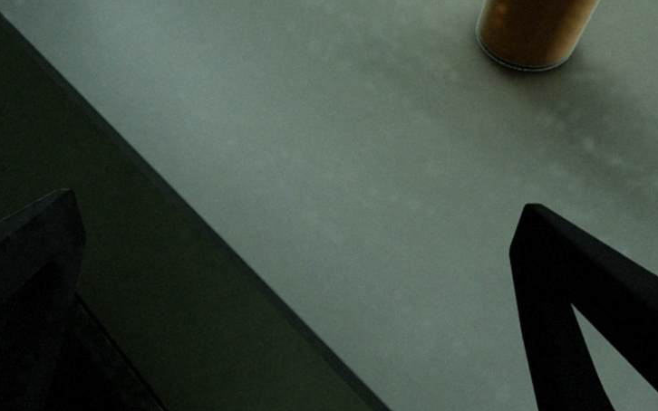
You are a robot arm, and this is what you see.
Prompt: I need to know which is nearer the camera, the point at (175, 121) or the point at (140, 5).
Response: The point at (175, 121)

Prompt: I need to know which is nearer the camera, the point at (610, 375) or the point at (16, 249).
Response: The point at (16, 249)

Prompt: I need to know which is nearer the camera, the point at (25, 42) or the point at (400, 387).
Response: The point at (400, 387)

Prompt: From this vantage point, how far off is the point at (432, 217) (cm)? No need to be exact.
Response: 34 cm

Prompt: Determine the distance from the point at (175, 121) to the point at (25, 42). Use cm. No need to be exact.
Response: 14 cm

